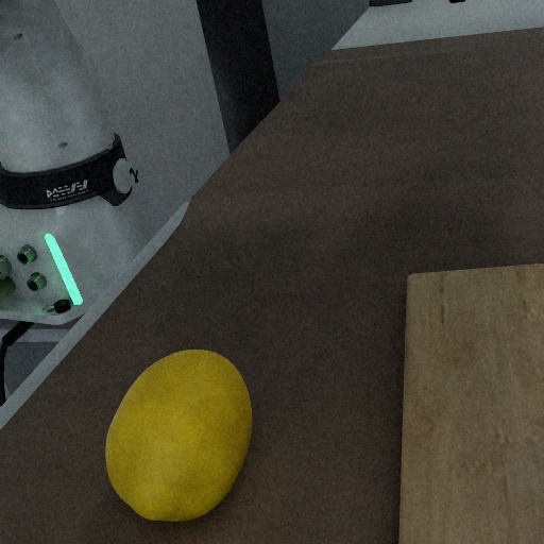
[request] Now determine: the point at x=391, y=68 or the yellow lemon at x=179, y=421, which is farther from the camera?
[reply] The point at x=391, y=68 is the farther one.
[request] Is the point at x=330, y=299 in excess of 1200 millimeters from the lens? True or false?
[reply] False
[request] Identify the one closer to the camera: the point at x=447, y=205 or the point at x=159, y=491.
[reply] The point at x=159, y=491 is nearer the lens.
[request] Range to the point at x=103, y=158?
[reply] 748 millimeters or so.
